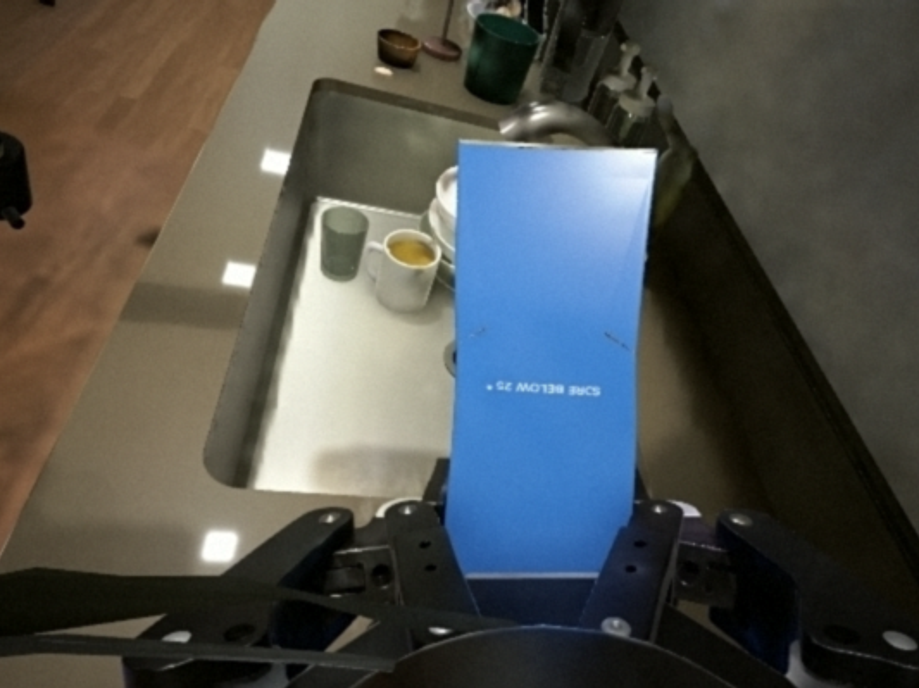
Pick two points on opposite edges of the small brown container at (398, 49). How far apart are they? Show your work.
Actual size: about 6.9 cm
Endpoints: (378, 49), (420, 49)
Size in the image = 420 - 378 = 42 px
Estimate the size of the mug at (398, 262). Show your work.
Actual size: about 12.5 cm
Endpoints: (384, 307), (410, 229)
Size in the image = sqrt((410 - 384)^2 + (307 - 229)^2) = 82 px
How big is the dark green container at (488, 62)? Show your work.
Actual size: about 15.4 cm
Endpoints: (484, 99), (511, 17)
Size in the image = sqrt((511 - 484)^2 + (99 - 17)^2) = 86 px
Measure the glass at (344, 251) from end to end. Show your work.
Actual size: about 11.2 cm
Endpoints: (344, 206), (344, 281)
Size in the image = 281 - 206 = 75 px
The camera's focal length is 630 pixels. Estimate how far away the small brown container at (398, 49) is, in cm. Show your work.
Depth = focal length * actual size / size in the image = 630 * 6.9 / 42 = 103.5 cm
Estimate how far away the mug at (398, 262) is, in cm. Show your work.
Depth = focal length * actual size / size in the image = 630 * 12.5 / 82 = 96.0 cm
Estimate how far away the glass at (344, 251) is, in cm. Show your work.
Depth = focal length * actual size / size in the image = 630 * 11.2 / 75 = 94.1 cm
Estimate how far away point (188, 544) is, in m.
0.43
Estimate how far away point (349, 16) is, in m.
1.15
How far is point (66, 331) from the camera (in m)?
1.56
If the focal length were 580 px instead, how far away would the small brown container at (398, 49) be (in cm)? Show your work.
Depth = focal length * actual size / size in the image = 580 * 6.9 / 42 = 95.3 cm
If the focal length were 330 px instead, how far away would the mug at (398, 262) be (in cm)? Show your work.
Depth = focal length * actual size / size in the image = 330 * 12.5 / 82 = 50.3 cm
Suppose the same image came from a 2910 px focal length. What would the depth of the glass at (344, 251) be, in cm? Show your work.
Depth = focal length * actual size / size in the image = 2910 * 11.2 / 75 = 434.6 cm
